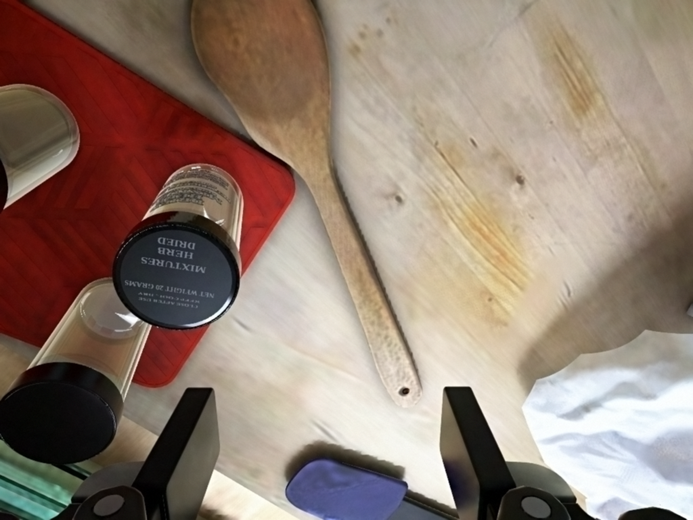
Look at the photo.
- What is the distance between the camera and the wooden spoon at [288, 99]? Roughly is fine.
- ~28 centimeters
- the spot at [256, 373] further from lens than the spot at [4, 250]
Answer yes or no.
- yes
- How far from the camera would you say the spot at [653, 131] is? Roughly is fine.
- ~33 centimeters
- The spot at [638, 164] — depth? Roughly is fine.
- ~34 centimeters
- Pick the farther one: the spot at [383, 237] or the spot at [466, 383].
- the spot at [466, 383]
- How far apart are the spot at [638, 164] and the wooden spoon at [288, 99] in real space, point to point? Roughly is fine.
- ~25 centimeters
